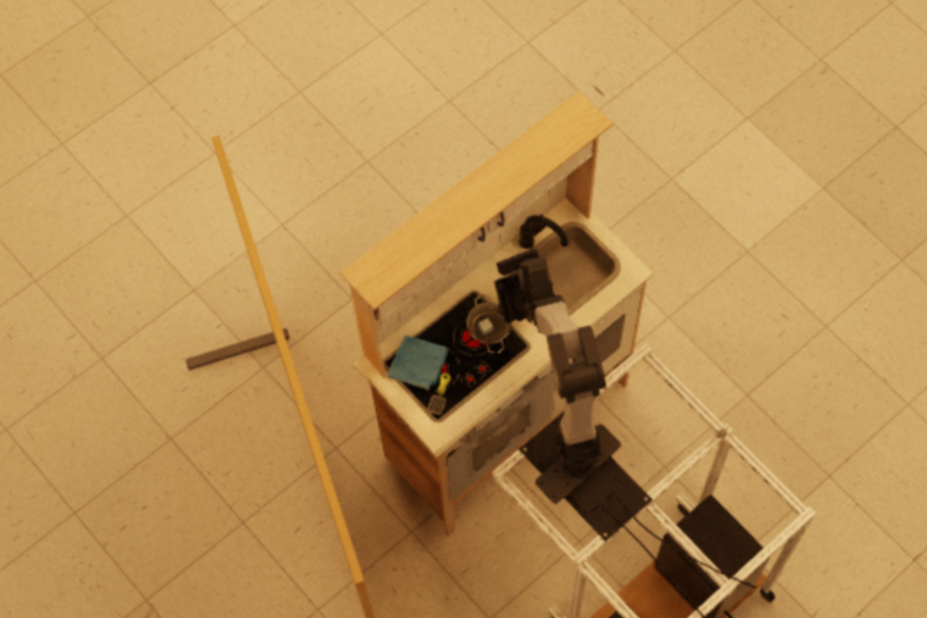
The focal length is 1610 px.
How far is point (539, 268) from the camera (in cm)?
335.7
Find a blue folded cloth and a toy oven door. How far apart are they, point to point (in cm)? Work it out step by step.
Blue folded cloth: pixel (423, 365), depth ~ 355.6 cm
Toy oven door: pixel (480, 454), depth ~ 377.5 cm
Gap across the image ~ 24.0 cm
Depth gap = 377.5 - 355.6 = 21.9 cm
Total distance = sqrt(gap across the image**2 + depth gap**2) = sqrt(24.0**2 + 21.9**2) = 32.5 cm
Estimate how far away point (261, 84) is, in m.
4.64
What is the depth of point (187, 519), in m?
4.12
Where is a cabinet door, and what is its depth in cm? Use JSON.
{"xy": [609, 330], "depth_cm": 378.5}
